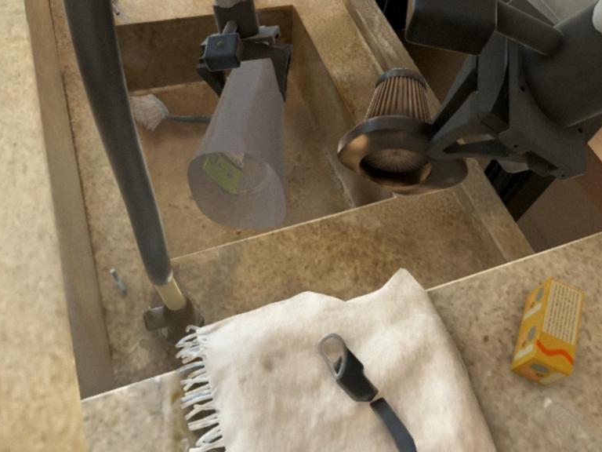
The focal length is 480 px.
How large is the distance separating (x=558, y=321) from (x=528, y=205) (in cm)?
81.8

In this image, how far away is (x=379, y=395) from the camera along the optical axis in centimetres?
37.5

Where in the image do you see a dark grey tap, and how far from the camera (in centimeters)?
(117, 126), 29.0 centimeters

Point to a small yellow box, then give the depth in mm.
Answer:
[539,340], 377 mm

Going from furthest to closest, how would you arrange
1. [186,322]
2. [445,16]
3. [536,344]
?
1. [186,322]
2. [536,344]
3. [445,16]

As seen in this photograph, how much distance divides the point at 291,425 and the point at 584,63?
0.30 metres

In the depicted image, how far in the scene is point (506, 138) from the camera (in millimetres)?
260

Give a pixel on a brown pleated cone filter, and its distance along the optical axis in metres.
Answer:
(390, 143), 0.361 metres

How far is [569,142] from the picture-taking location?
10.93 inches

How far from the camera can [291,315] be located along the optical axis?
1.346 ft

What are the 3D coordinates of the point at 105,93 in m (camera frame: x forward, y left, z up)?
(0.271, 0.106, 0.072)

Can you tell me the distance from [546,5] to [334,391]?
612mm

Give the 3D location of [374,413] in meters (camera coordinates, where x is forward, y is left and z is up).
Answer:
(0.371, -0.057, -0.144)

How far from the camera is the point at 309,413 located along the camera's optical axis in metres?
0.37

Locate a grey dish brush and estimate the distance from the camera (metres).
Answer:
[154, 111], 0.845 metres

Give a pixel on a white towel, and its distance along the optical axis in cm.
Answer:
(433, 402), 36.7 cm

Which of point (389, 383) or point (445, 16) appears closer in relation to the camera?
point (445, 16)

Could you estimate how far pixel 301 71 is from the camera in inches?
35.99

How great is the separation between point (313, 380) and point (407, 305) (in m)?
0.10

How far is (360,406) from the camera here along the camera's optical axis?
370 mm

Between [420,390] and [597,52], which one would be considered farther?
[420,390]

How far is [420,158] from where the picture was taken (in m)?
0.40

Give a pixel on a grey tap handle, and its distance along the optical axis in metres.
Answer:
[153, 324], 0.499 metres
